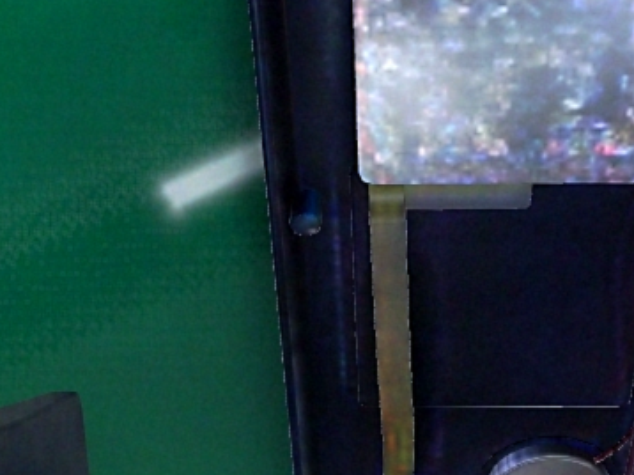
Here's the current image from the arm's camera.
depth of the spot at column 461, row 186
Round it.
The camera is 0.15 meters from the spot at column 461, row 186.

How far is the spot at column 2, row 365 from where the picture was taken? Round it.
About 0.18 meters.

Depth estimate for the spot at column 631, row 314, please. Round it.
Depth: 0.16 meters.

Let me know the depth of the spot at column 500, row 314. Round it.
0.16 meters, roughly.

